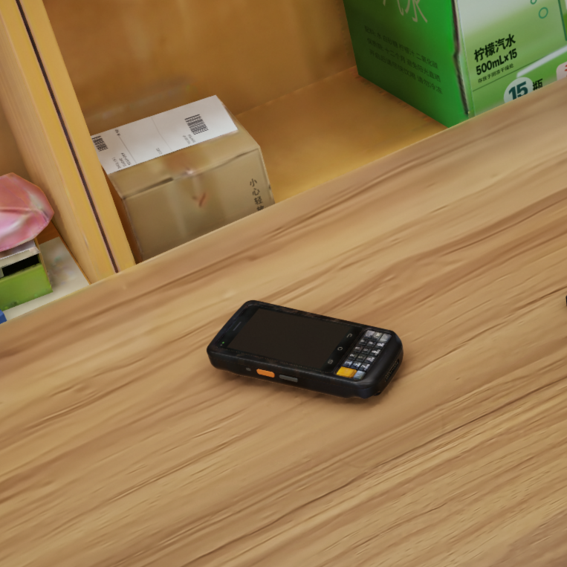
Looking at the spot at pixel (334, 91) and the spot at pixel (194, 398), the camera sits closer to the spot at pixel (194, 398).
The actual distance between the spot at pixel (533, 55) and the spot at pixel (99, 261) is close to 506 mm.
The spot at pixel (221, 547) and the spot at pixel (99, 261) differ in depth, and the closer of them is the spot at pixel (221, 547).
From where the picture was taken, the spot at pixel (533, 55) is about 1315 mm away.
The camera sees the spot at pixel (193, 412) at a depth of 1000 mm.
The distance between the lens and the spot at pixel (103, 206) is 1160 mm.
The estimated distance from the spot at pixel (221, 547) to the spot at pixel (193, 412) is 154 mm.
